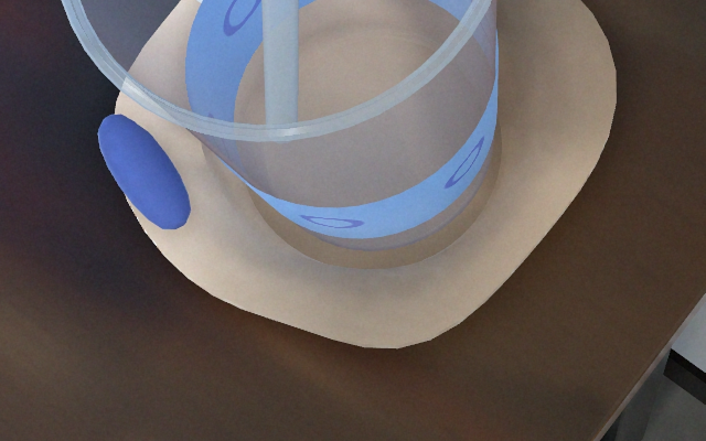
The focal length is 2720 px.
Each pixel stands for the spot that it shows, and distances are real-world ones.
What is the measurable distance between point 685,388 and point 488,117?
0.810m

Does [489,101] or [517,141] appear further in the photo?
[517,141]

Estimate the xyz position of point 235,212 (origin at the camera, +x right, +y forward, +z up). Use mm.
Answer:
(-28, 653, 2)

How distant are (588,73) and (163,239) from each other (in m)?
0.109

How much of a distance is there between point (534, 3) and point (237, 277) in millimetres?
98

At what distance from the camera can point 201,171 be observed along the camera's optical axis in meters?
0.652

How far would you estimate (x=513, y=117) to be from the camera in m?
0.673

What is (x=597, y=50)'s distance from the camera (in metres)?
0.653

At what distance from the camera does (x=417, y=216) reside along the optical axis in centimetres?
64.1

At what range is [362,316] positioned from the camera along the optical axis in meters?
0.635

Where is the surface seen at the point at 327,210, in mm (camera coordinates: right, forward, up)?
(-6, 618, 2)

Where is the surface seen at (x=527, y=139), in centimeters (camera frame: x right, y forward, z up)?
(4.2, 65.7, 2.0)

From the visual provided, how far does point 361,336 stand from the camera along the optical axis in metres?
0.635

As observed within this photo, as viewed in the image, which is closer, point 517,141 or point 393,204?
point 393,204

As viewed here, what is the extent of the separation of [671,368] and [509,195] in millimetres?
770

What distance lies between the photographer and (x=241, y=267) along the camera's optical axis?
0.643 metres

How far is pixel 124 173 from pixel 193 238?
2.3 cm

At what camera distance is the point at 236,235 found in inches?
25.53

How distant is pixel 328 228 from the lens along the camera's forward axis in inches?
25.28
